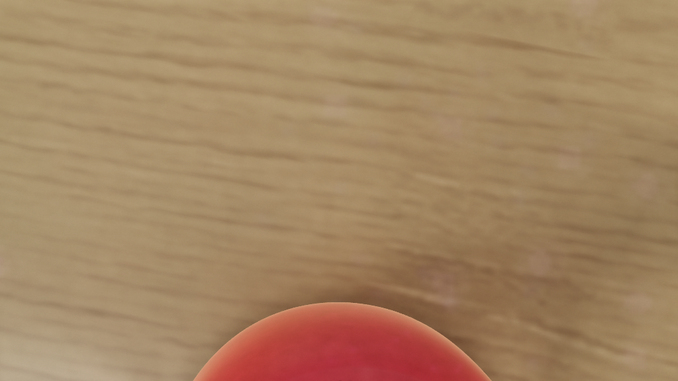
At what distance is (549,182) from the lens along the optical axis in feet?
0.567

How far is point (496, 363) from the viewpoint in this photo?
0.566ft

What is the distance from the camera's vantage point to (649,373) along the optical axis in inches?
6.78

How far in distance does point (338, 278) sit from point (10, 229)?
0.082 meters

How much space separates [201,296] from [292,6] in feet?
0.248

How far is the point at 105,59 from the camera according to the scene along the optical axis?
0.174m

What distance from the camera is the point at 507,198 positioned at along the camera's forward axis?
0.173 metres

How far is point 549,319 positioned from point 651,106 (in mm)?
59

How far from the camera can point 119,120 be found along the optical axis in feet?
0.570

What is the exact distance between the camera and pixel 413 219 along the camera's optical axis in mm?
173

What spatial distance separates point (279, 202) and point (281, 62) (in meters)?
0.035

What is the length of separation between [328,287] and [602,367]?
7.0 centimetres

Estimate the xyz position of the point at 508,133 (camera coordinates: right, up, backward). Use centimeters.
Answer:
(4.2, 1.4, -17.3)

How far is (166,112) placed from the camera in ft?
0.570

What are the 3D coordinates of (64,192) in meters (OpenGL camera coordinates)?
(-0.068, -0.001, -0.174)

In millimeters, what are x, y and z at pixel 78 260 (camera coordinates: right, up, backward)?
(-65, -17, -173)

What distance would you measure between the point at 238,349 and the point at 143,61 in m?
0.084

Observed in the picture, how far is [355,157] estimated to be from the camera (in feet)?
0.569
